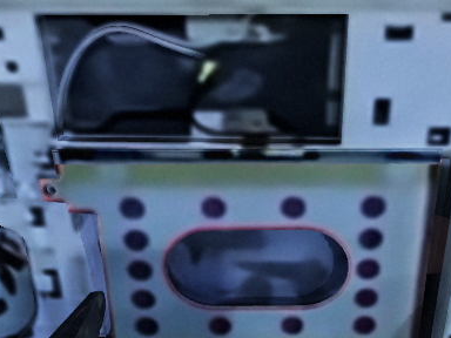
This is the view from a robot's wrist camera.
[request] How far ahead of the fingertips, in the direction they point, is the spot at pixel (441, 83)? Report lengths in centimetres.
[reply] ~0.6 centimetres
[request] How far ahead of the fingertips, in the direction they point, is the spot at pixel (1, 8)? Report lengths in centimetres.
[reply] ~0.8 centimetres
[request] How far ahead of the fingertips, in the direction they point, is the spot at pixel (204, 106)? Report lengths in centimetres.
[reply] ~0.8 centimetres
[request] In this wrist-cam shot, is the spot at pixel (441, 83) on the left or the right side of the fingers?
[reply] right
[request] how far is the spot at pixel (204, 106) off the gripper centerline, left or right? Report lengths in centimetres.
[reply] left 2.2 centimetres
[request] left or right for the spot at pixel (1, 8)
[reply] left
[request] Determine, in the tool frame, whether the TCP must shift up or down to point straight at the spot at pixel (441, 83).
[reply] up
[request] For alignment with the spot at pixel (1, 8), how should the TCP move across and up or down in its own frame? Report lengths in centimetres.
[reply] left 6.8 centimetres, up 7.3 centimetres
